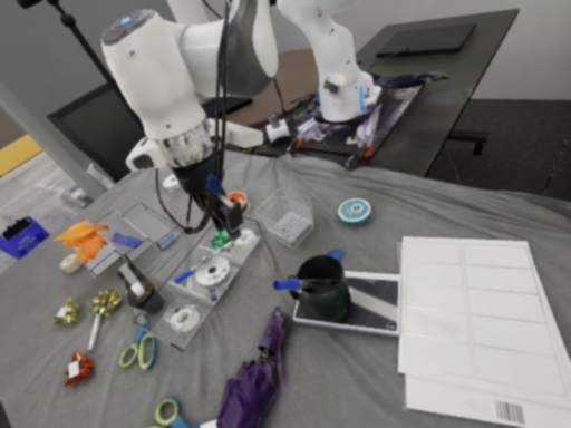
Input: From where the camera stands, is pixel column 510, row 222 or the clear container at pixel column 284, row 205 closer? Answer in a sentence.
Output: In this photo, of pixel column 510, row 222 and the clear container at pixel column 284, row 205, the one closer to the camera is pixel column 510, row 222.
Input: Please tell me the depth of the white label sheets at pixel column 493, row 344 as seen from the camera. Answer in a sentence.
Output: The image puts the white label sheets at pixel column 493, row 344 at a depth of 18.5 inches.
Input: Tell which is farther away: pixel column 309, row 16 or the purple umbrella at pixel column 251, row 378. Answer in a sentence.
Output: Between pixel column 309, row 16 and the purple umbrella at pixel column 251, row 378, the more distant from the lens is pixel column 309, row 16.
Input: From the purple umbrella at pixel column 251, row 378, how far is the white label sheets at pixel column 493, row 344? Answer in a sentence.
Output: The direct distance between the purple umbrella at pixel column 251, row 378 and the white label sheets at pixel column 493, row 344 works out to 15.1 inches.
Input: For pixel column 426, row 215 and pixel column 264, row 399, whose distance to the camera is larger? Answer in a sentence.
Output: As for pixel column 426, row 215 and pixel column 264, row 399, the farther away is pixel column 426, row 215.
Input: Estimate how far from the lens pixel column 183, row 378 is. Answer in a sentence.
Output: From where the picture was taken, pixel column 183, row 378 is about 22.9 inches away.
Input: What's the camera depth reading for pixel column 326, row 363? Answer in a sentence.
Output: Pixel column 326, row 363 lies at roughly 20.7 inches from the camera.
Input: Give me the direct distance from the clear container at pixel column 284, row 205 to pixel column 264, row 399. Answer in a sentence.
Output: The actual distance between the clear container at pixel column 284, row 205 and pixel column 264, row 399 is close to 16.9 inches.
